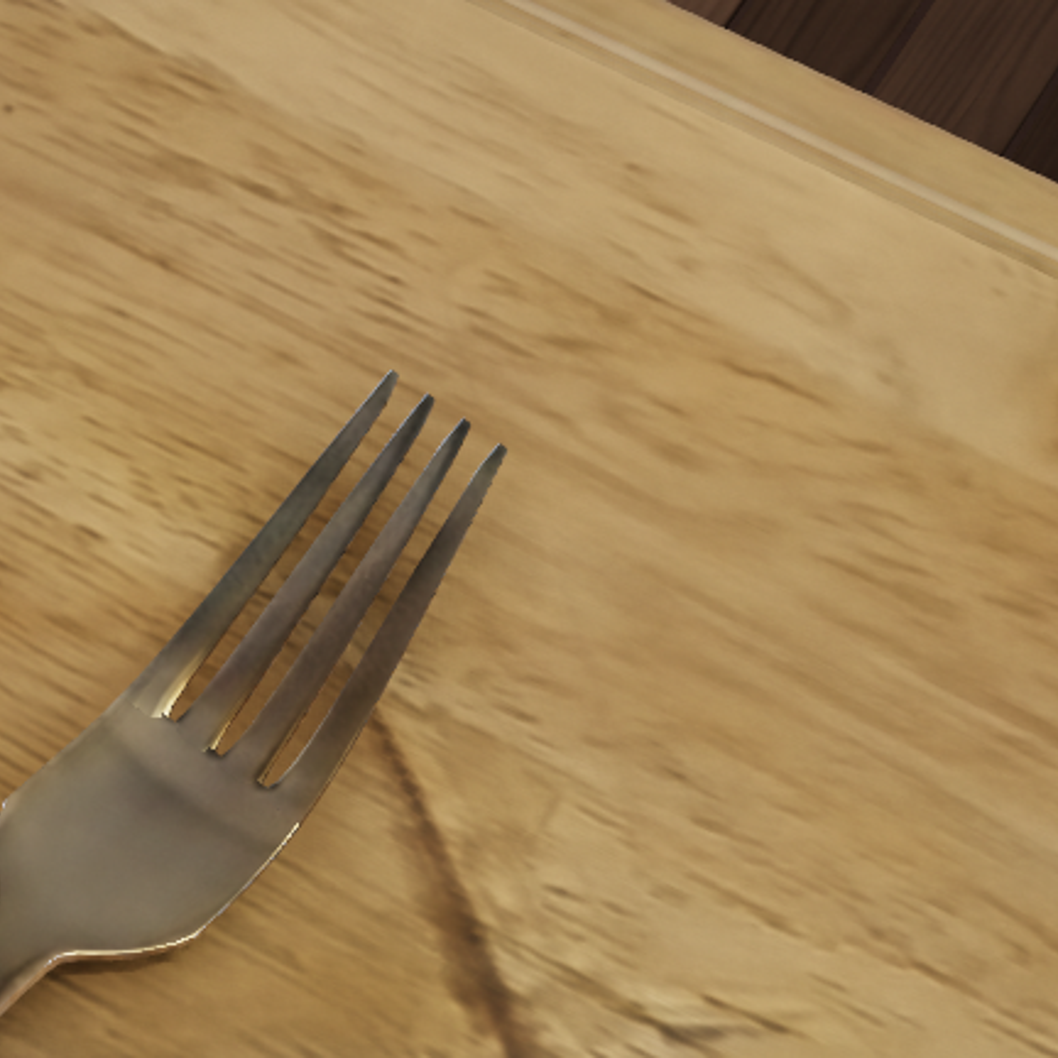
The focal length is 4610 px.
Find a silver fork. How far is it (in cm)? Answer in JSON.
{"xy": [86, 863], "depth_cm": 51.1}
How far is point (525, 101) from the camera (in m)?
0.569
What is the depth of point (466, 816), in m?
0.517
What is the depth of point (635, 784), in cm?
51.9
